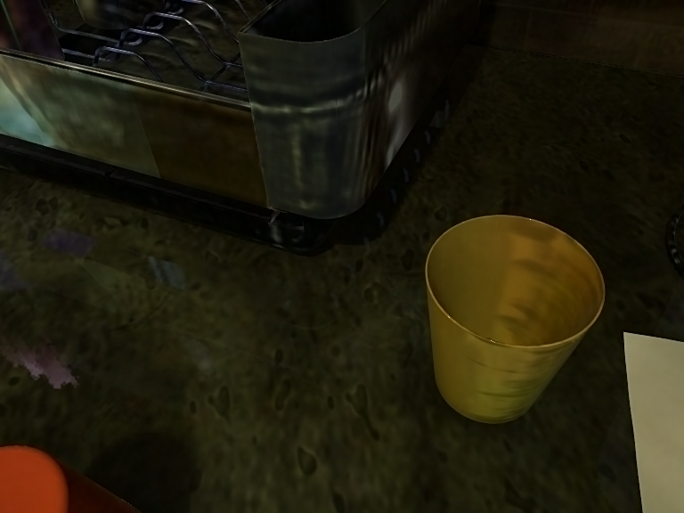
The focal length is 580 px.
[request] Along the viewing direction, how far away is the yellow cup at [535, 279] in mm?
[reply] 295
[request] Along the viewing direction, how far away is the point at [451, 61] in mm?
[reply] 428
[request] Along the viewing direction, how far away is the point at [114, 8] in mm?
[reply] 512
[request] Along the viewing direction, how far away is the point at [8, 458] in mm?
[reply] 206
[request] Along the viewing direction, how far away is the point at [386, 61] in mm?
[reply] 298
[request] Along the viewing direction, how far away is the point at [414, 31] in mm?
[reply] 326
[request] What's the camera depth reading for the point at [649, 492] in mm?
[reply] 271
